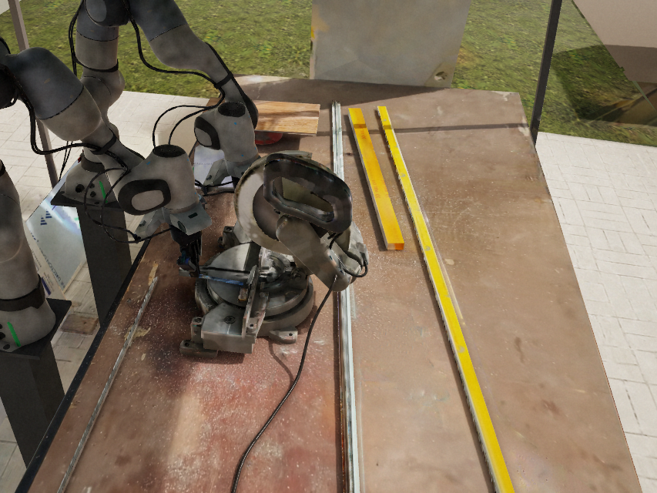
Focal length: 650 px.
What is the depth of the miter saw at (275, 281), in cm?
153.4
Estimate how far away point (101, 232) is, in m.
2.114
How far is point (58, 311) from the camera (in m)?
1.632
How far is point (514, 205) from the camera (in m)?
2.115
